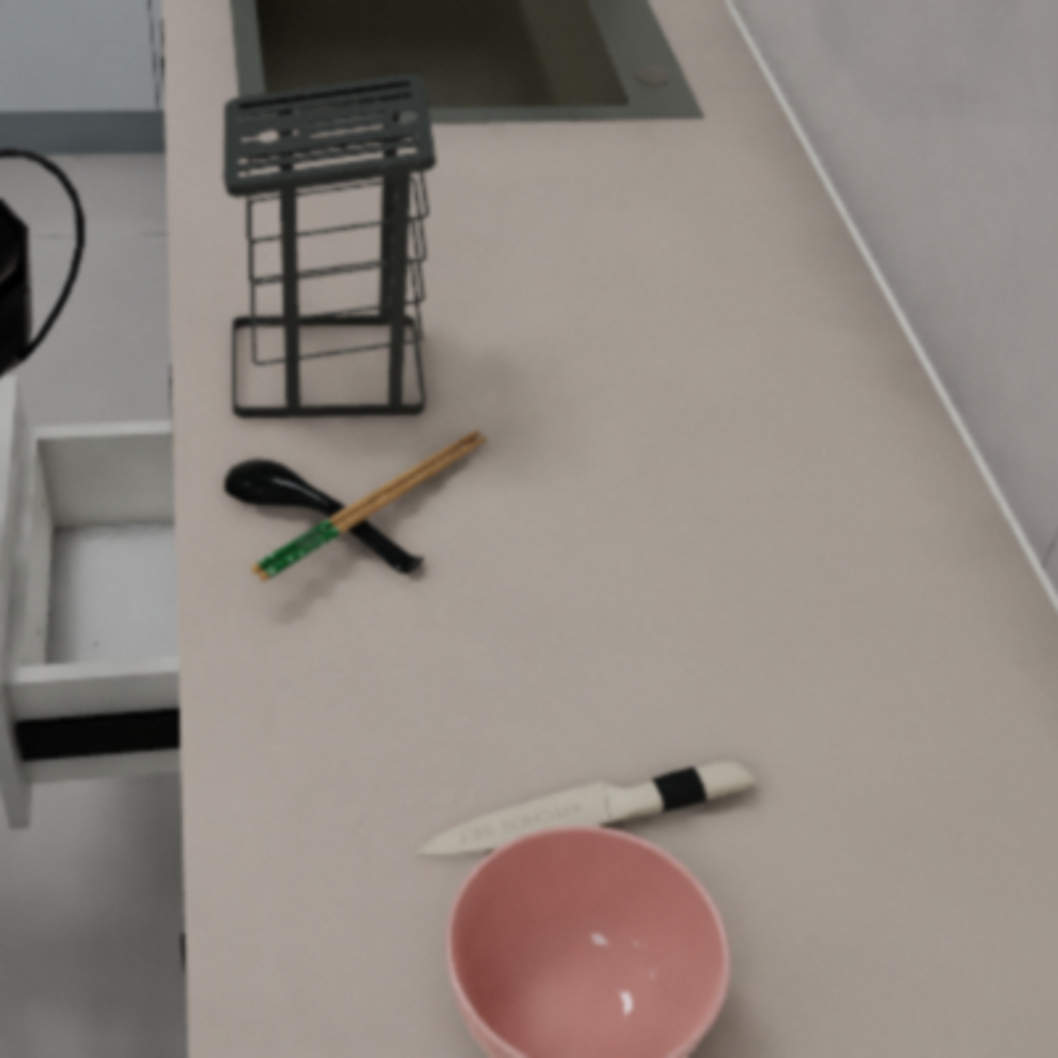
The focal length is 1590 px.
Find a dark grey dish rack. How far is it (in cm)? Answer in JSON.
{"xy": [366, 167], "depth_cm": 102.7}
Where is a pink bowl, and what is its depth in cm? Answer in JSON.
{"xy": [548, 966], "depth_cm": 85.3}
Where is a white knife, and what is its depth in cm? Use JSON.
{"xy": [572, 802], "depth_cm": 93.4}
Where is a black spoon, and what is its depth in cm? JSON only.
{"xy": [281, 482], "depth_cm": 108.3}
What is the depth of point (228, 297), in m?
1.26
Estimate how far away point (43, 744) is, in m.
1.37
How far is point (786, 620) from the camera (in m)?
1.06
